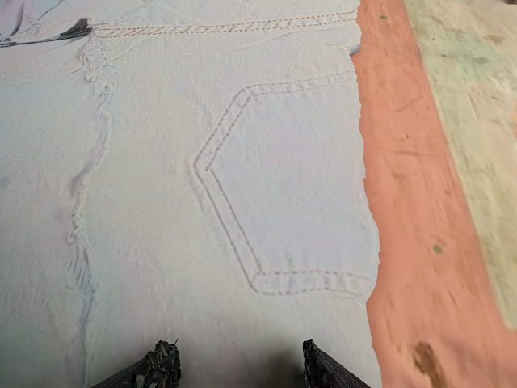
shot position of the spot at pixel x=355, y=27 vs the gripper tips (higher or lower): higher
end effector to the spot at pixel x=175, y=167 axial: 1.5 inches
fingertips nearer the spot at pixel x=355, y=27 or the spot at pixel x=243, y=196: the spot at pixel x=243, y=196
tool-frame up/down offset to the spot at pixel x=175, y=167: up: 2.6 inches
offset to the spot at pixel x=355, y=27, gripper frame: right: 2.7 inches; up: 6.3 inches; forward: 3.1 inches
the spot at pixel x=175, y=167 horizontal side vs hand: left
